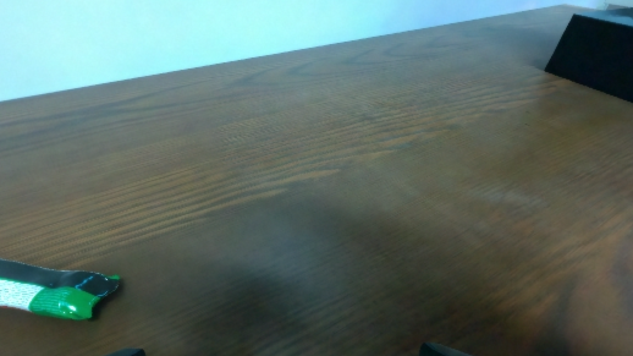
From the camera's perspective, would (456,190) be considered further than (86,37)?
No

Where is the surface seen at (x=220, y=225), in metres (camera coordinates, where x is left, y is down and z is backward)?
(0.079, 0.039, -0.247)

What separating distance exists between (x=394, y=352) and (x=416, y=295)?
0.145ft

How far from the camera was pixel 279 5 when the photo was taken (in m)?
0.63

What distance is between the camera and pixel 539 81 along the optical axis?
542mm

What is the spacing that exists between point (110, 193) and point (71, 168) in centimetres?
6.7

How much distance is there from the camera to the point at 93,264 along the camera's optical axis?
8.19 inches

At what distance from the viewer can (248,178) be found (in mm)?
299

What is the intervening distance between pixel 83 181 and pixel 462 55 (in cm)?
63.7

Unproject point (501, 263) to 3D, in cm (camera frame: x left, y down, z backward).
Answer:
(-13.2, 6.3, -23.9)

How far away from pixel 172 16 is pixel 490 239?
1.836 feet

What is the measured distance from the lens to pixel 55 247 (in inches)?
8.54

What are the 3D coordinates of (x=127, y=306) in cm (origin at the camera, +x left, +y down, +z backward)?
(12.1, 8.2, -18.6)

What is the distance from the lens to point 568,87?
1.726 feet

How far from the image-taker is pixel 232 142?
1.142 ft

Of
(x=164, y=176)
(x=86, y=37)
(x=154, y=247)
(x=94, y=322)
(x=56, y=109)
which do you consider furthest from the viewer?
(x=86, y=37)

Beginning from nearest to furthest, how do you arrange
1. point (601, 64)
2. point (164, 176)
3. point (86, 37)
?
point (164, 176) < point (86, 37) < point (601, 64)

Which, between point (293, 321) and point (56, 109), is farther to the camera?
point (56, 109)

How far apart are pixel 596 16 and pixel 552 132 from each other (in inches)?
9.64

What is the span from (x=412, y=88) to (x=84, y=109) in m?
0.45

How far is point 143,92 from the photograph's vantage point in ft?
1.44

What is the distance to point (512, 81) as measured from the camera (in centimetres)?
53.7
